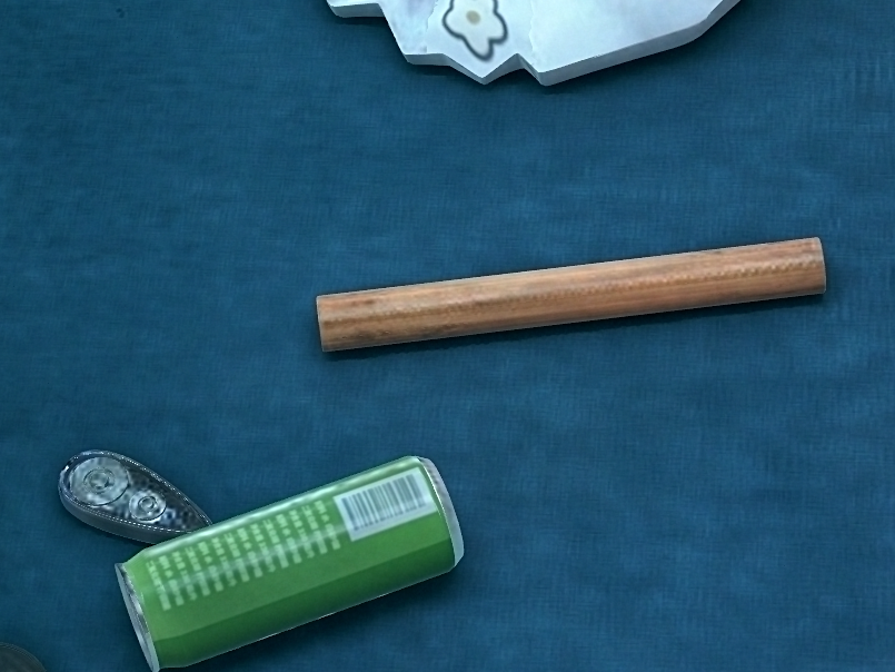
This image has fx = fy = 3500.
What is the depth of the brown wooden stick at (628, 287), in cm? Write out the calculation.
True size ≈ 23.9 cm
Edge pixels: (319, 324), (824, 264)
Apparent size = √((824 - 319)² + (324 - 264)²) = 509 px
Depth = focal length × true size / apparent size = 3500 × 23.9 / 509 = 164.3 cm
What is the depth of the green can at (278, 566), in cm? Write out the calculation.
True size ≈ 14.9 cm
Edge pixels: (131, 619), (452, 505)
Apparent size = √((452 - 131)² + (619 - 505)²) = 341 px
Depth = focal length × true size / apparent size = 3500 × 14.9 / 341 = 152.9 cm
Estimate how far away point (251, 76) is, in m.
1.763
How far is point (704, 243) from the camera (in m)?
1.689
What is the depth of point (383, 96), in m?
1.752
